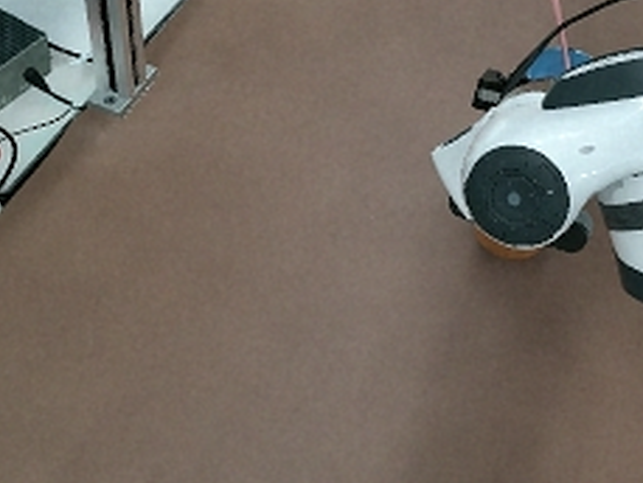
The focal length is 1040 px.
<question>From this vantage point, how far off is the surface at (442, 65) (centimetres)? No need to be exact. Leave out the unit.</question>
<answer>129</answer>
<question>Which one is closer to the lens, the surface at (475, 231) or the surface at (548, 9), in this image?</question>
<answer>surface at (475, 231)</answer>
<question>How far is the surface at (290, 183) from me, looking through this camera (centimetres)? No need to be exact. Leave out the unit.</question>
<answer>116</answer>
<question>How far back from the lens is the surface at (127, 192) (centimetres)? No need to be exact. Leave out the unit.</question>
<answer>114</answer>
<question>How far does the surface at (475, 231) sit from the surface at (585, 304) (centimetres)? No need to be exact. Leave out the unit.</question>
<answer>14</answer>
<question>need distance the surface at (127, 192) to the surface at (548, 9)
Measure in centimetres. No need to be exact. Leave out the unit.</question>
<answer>61</answer>
